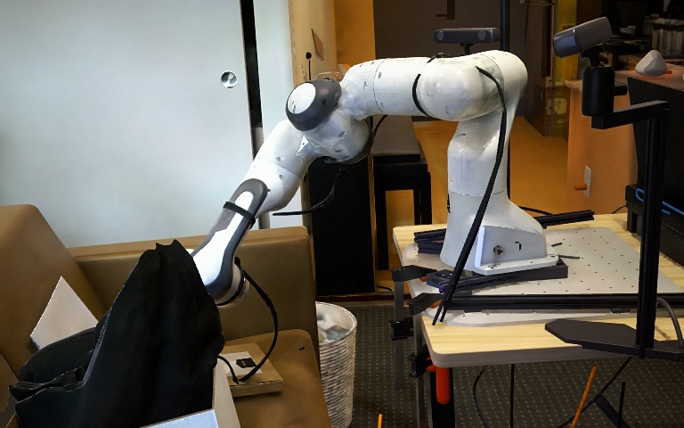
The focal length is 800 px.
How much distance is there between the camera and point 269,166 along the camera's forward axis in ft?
5.267

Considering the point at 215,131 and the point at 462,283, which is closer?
the point at 462,283

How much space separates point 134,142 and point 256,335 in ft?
4.540

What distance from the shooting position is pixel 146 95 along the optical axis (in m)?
3.079

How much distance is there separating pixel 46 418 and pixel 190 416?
29.2 cm

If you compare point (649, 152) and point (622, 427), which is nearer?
point (649, 152)

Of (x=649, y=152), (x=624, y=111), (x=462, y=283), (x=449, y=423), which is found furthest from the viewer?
(x=449, y=423)

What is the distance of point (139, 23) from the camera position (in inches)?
118.09

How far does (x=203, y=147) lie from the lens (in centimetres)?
313.0

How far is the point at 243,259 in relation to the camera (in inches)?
78.63

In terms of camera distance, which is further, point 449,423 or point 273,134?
point 449,423

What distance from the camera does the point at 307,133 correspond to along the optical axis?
5.158 feet

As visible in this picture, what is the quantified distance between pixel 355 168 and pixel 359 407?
1073mm

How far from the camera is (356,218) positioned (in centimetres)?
331.3

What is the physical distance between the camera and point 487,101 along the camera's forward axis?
1378 mm

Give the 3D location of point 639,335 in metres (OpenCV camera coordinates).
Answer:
(0.451, 0.185, 1.209)

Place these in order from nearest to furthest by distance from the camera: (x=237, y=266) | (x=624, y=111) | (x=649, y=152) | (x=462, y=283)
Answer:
(x=624, y=111) → (x=649, y=152) → (x=462, y=283) → (x=237, y=266)

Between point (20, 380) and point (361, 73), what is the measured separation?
32.40 inches

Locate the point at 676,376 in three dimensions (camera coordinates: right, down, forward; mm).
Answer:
(1091, 530, 2597)

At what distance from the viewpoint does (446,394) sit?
1.436 meters

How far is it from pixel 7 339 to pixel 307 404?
612mm

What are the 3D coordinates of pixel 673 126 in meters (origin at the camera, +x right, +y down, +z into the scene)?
(0.637, -0.168, 1.528)

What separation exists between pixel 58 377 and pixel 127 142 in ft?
6.567
